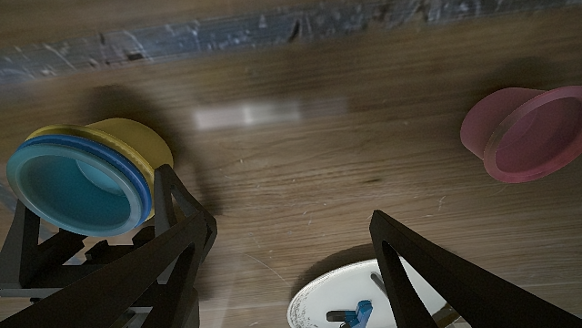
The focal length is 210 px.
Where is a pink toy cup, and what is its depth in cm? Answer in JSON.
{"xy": [529, 125], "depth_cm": 17.0}
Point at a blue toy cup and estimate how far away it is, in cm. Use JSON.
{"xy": [97, 148], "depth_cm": 12.3}
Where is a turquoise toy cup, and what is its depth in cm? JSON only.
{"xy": [45, 170], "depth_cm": 14.0}
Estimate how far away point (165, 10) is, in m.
0.133
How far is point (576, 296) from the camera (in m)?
0.330
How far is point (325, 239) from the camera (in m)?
0.248
